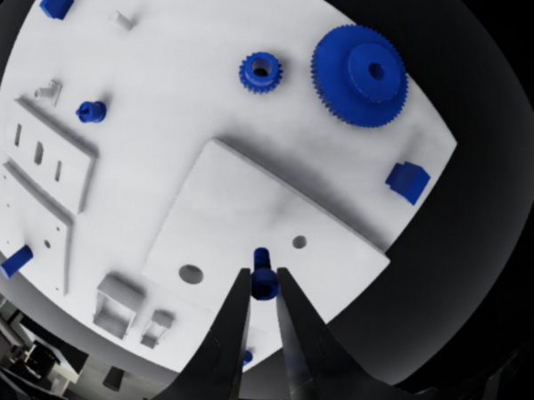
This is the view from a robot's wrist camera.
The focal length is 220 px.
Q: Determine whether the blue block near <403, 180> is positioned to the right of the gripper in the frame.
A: Yes
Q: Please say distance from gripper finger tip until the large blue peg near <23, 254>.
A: 233 millimeters
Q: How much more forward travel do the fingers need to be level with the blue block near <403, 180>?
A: 37 millimeters
